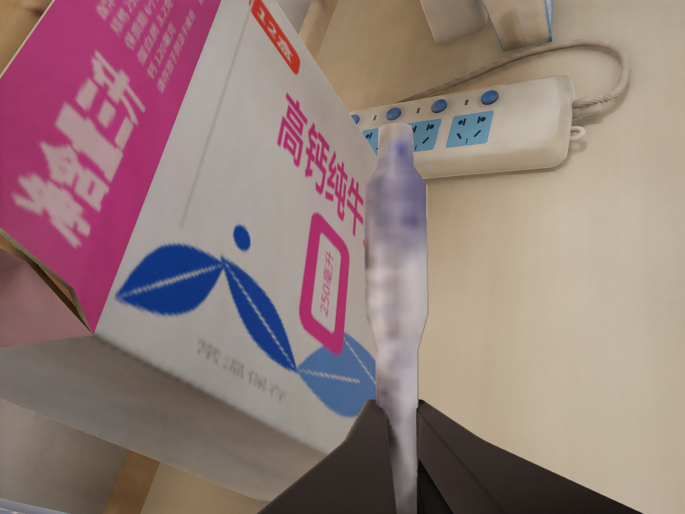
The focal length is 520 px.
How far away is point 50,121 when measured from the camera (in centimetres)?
13.9

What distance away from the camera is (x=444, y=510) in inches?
4.03

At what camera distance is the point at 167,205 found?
18.0cm

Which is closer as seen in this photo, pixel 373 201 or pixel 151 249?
pixel 373 201

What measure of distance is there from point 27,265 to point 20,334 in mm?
31

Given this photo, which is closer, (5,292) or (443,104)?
(5,292)

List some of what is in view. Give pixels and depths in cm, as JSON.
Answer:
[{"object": "off-white power cord", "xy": [623, 79], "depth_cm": 37.5}]

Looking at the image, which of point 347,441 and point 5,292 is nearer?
point 347,441

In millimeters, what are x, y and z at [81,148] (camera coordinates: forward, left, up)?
(148, 74, 31)

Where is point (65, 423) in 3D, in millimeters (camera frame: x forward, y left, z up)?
(240, 128, -77)

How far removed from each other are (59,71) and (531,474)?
152 mm

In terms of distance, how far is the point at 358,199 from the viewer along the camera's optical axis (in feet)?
1.100

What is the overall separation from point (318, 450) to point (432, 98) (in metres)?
0.314

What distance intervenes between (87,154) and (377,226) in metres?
0.093

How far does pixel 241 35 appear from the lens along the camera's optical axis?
0.820 feet

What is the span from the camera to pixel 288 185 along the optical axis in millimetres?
259

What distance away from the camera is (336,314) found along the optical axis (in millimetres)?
274

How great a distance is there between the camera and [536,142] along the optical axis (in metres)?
0.361
